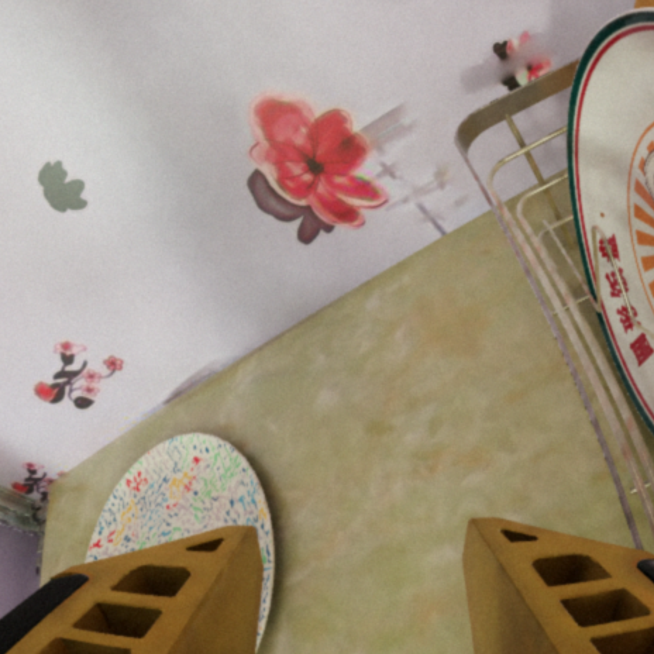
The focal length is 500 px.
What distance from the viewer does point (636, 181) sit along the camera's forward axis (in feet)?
0.607

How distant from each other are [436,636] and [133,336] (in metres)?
0.332

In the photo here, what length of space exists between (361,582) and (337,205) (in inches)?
9.84

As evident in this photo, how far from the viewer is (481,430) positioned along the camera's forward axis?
276mm

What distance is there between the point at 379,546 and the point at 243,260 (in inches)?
8.87

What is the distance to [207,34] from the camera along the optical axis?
0.253 meters

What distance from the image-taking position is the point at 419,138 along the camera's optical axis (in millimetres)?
318

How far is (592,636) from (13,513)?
2.442ft

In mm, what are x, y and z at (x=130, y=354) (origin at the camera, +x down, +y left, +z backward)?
(23, 177, -428)

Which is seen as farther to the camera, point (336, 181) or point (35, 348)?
point (35, 348)

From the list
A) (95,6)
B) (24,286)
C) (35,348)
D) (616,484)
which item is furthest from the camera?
(35,348)

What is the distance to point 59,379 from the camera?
0.438 metres

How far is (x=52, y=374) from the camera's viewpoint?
432mm

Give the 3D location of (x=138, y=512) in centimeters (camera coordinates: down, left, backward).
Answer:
(16.7, 17.4, -41.7)

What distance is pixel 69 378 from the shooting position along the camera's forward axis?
43.9 centimetres

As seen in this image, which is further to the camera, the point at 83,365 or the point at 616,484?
the point at 83,365

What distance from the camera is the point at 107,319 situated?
39.6 centimetres
